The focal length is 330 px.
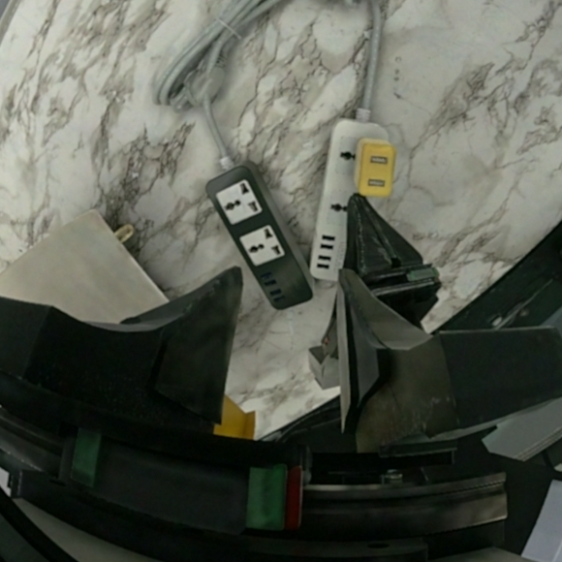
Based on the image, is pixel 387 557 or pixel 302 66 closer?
pixel 387 557

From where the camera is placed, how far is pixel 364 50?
0.243 metres

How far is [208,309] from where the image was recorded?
112mm

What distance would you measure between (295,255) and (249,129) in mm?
133

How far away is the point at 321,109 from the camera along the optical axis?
278 millimetres

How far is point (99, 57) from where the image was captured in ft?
0.864

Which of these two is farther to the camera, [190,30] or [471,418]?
[190,30]

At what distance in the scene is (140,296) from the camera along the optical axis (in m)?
0.288

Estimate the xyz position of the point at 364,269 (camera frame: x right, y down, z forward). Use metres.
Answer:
(0.055, -0.007, 0.214)

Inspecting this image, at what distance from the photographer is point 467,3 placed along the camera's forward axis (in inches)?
7.78

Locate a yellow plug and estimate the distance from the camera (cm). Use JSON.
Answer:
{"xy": [376, 180], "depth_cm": 23.8}

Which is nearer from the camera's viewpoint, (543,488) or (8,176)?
(543,488)

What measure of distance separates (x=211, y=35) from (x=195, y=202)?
17.3 cm

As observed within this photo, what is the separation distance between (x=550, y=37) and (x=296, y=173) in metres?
0.325

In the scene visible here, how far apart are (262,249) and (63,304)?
0.628 feet

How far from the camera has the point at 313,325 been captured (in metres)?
0.410

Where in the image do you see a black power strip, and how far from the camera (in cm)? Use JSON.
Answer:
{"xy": [283, 287], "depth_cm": 34.8}

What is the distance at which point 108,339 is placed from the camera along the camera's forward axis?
0.058m

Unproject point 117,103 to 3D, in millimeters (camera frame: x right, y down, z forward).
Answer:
(-180, -184, 290)
